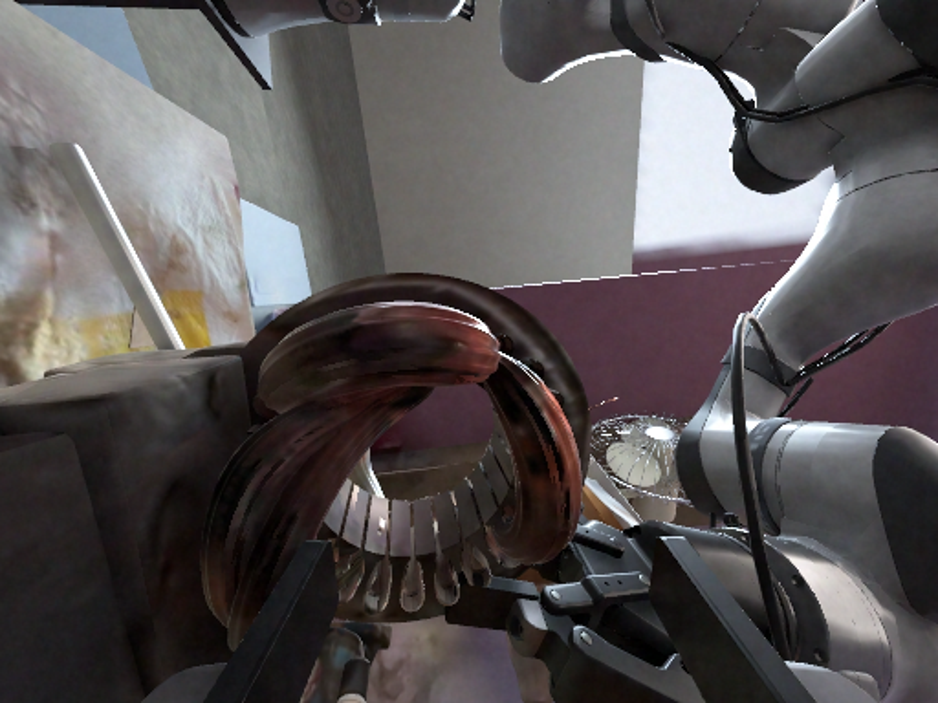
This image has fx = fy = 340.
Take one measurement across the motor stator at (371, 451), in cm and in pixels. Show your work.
True size ≈ 12.7 cm
Edge pixels: (220, 477), (589, 416)
Size in pixels = √((589 - 220)² + (477 - 416)²) = 374 px
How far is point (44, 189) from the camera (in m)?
0.193
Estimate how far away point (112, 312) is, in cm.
22.9
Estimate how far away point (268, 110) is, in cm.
125.4
